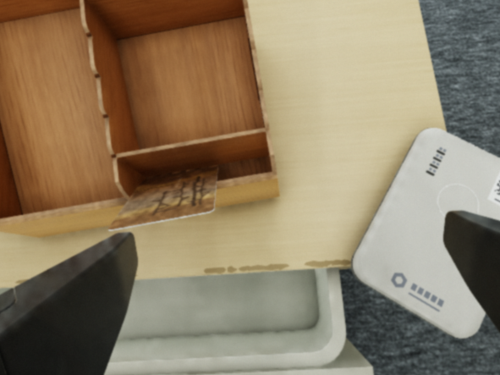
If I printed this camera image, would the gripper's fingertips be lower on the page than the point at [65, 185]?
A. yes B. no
A
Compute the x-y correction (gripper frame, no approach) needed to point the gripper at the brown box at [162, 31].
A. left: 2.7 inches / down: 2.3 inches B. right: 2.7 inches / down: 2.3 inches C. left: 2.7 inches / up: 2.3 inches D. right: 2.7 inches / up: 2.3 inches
C
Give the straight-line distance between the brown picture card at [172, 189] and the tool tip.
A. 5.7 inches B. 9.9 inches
A
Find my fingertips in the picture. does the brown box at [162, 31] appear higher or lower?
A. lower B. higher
B
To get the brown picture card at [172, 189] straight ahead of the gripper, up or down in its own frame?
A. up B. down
B
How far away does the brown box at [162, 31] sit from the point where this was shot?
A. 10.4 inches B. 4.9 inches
A
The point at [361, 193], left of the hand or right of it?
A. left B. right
B
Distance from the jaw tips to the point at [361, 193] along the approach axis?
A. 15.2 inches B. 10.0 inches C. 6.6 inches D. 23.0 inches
C
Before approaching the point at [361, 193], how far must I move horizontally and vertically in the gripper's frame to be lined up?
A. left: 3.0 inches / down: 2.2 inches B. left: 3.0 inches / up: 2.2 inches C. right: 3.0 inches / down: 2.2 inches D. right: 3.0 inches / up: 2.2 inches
C
